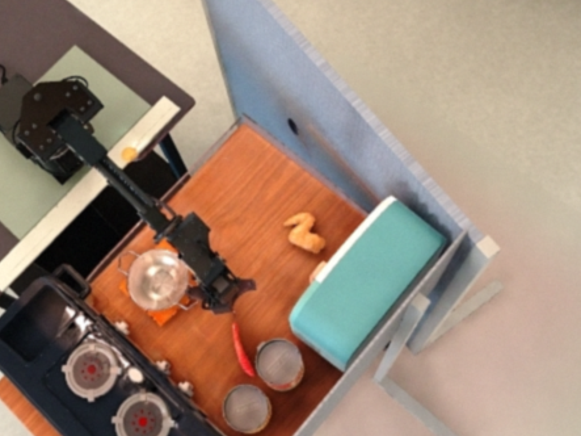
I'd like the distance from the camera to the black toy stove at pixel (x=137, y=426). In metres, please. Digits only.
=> 1.011
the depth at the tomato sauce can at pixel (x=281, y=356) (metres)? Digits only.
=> 1.006
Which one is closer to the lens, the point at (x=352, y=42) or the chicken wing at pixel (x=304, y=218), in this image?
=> chicken wing at pixel (x=304, y=218)
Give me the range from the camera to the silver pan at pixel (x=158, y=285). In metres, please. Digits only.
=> 1.117
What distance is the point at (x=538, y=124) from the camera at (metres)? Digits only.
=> 1.918
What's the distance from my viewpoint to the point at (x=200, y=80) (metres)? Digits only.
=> 2.021
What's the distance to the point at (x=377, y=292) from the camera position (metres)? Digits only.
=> 0.949
